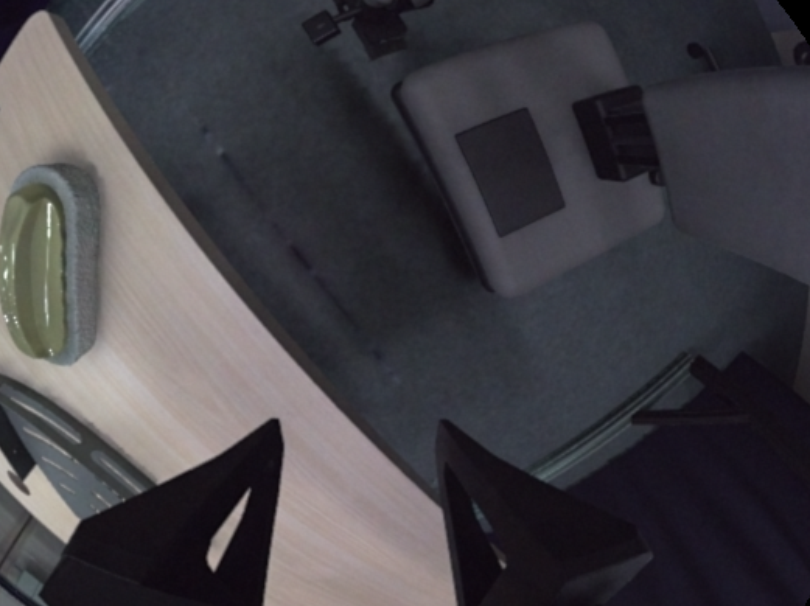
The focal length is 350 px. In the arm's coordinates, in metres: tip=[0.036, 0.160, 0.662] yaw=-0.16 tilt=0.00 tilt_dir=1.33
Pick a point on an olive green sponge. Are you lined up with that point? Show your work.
Olive green sponge: pixel (28, 257)
Going straight down, the gripper lands at: (365, 211)
Offset right in the picture ~ -0.189 m
Offset up in the picture ~ 0.059 m (as if seen from straight overhead; perspective puts the point's pixel below the landing spot)
Picture right, in the arm's axes = (cos(yaw), sin(yaw)) = (cos(-0.16), sin(-0.16)) = (0.987, -0.159)
Picture up, in the arm's axes = (-sin(yaw), cos(yaw)) = (0.159, 0.987)
Move = offset right * picture right + offset up * picture up = -0.189 * (0.987, -0.159) + 0.059 * (0.159, 0.987) = (-0.177, 0.088) m
New position = tip + move = (0.036, 0.160) + (-0.177, 0.088) = (-0.141, 0.248) m
Length of the move = sqrt((-0.177)**2 + 0.088**2) = 0.198 m
Lined up (within 0.02 m)? 0.198 >= 0.02, so no
